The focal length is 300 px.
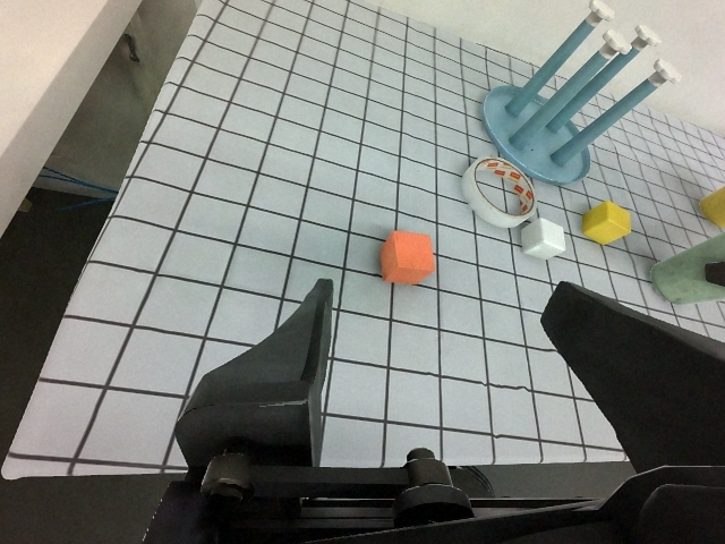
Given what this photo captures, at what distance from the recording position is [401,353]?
252 millimetres

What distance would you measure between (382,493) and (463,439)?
0.741ft

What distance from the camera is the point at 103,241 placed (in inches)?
8.33

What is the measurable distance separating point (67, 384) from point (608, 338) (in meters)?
0.275

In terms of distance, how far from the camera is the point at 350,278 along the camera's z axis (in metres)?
0.264

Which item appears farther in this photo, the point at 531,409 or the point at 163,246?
the point at 531,409

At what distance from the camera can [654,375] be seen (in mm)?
87

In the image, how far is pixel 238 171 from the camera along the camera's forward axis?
0.886 ft

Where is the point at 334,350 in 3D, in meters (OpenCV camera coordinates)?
(-0.023, 0.062, 0.234)

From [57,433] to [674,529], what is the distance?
0.840 feet

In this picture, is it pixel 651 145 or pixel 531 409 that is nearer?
pixel 531 409

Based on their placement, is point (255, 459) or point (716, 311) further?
point (716, 311)

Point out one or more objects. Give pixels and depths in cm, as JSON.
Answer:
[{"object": "orange block", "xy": [404, 260], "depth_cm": 24.7}, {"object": "white block", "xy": [535, 238], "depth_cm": 33.2}, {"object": "yellow block", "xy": [612, 217], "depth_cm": 36.7}, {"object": "white tape roll", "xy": [493, 213], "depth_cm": 33.4}, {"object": "blue cup stand", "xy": [542, 135], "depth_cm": 45.2}]

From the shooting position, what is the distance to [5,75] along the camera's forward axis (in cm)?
22.0

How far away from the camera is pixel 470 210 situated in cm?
34.7

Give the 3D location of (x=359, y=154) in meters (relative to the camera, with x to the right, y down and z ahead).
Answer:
(-0.004, -0.129, 0.326)

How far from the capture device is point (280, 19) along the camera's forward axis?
374mm

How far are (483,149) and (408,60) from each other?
170 mm
